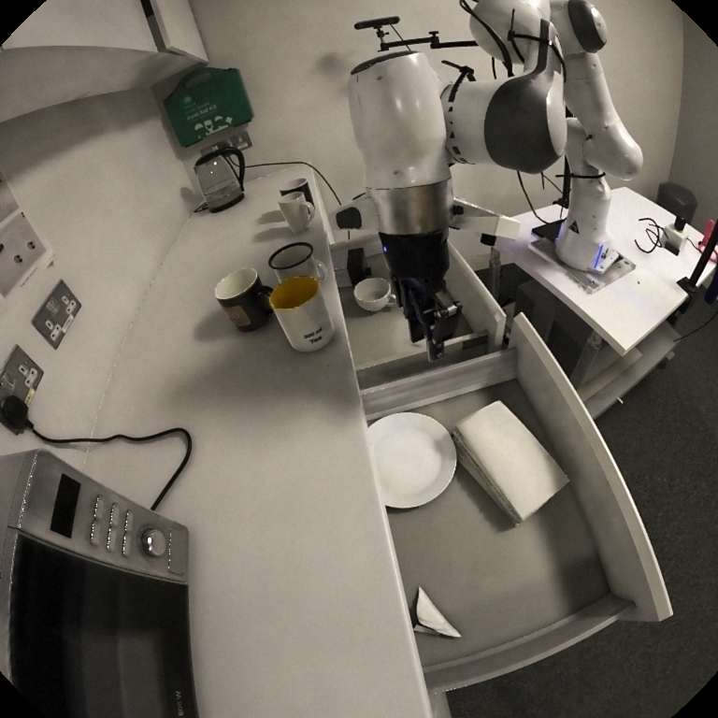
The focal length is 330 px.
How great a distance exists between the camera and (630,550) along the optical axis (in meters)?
0.296

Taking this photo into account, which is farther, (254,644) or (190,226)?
(190,226)

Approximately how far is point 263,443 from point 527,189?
1.949 metres

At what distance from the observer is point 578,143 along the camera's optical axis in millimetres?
523

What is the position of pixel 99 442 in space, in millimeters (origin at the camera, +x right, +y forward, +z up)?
(-524, 502, -169)

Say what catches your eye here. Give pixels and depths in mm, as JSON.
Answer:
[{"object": "wall socket", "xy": [28, 378], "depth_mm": 380}, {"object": "white mug", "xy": [287, 256], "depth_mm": 642}, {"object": "black mug", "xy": [245, 283], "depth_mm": 616}]

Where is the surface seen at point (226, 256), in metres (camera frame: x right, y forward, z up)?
(-0.375, 0.849, 0.291)

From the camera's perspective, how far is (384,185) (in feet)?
0.872

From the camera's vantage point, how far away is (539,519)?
1.495 ft

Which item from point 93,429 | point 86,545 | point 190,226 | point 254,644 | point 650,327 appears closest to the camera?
point 86,545

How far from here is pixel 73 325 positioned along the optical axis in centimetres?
52.6

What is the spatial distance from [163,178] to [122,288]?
61.1cm

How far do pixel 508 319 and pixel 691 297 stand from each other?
740mm

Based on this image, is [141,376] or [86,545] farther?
[141,376]

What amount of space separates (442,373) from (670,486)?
4.357ft

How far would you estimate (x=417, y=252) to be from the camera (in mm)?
309

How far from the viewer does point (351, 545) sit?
13.05 inches

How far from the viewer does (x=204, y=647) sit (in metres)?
0.259
